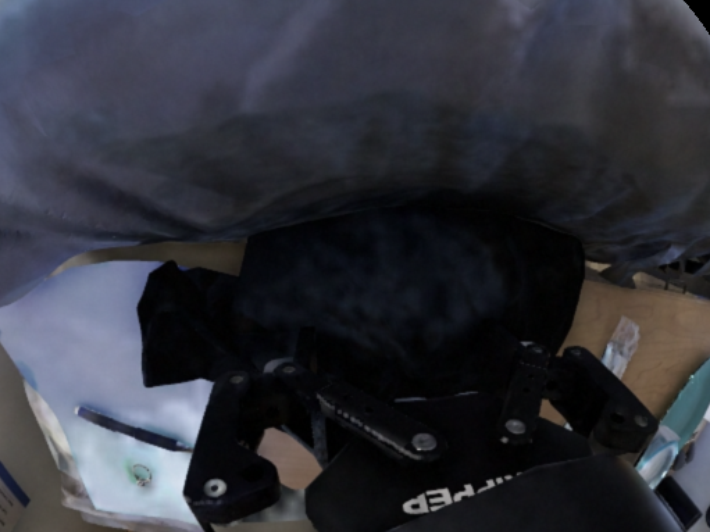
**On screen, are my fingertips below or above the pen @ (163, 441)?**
above

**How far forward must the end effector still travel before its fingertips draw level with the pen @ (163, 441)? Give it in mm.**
14mm

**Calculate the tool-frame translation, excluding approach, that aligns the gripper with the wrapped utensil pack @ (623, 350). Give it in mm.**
right 260mm, down 53mm

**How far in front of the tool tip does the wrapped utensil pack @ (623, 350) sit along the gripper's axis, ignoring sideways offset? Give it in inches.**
1.3in

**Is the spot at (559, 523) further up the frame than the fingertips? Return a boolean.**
false

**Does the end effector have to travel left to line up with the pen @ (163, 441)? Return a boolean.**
true

